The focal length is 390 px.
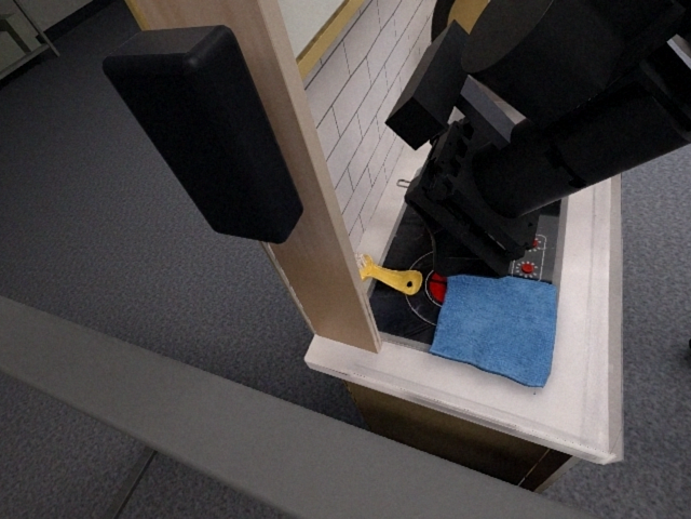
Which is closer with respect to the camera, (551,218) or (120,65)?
(120,65)

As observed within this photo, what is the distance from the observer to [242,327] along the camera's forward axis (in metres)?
1.24

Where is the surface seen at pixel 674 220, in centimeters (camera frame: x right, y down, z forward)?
(97.1, -11.6, 116.5)

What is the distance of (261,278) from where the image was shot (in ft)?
4.43

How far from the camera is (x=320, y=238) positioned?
10.69 inches

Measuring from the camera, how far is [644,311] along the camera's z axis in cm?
101.8

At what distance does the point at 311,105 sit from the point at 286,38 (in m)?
0.17

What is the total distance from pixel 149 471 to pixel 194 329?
0.42m

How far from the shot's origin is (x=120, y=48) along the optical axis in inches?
6.15

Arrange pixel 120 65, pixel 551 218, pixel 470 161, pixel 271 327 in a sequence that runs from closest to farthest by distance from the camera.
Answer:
pixel 120 65 → pixel 470 161 → pixel 551 218 → pixel 271 327

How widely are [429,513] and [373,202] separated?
41.3cm

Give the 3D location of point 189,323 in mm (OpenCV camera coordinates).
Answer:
(-523, 215, 1293)

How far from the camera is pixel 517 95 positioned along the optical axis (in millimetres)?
189

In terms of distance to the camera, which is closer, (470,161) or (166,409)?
(166,409)

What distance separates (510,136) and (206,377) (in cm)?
23.2

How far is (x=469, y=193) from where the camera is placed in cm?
26.1

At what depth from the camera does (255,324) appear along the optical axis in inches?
48.70
